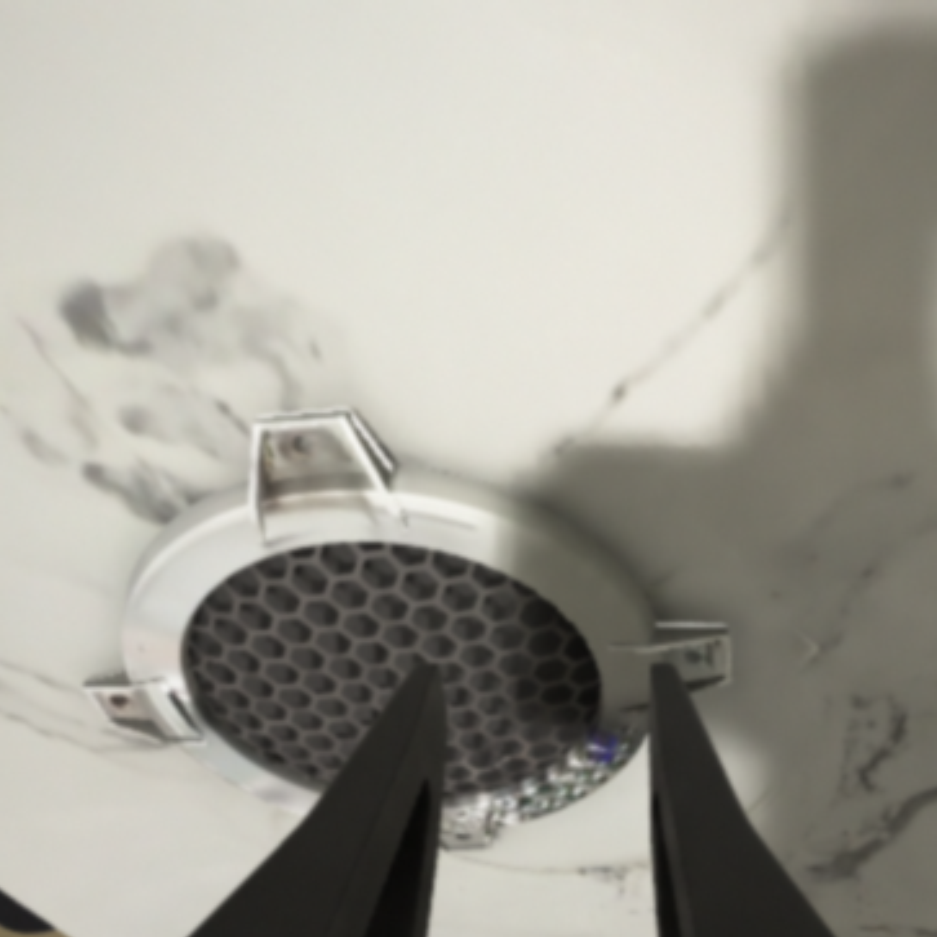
So is the surface at x=654, y=569 left of the fingers, or right of them?
1) right
2) left
Answer:
1
So is the surface at x=718, y=40 left of the fingers, or right of them?
1) right
2) left
Answer:
1
So is the surface at x=416, y=473 left of the fingers, or right of them?
1) left
2) right
Answer:
1
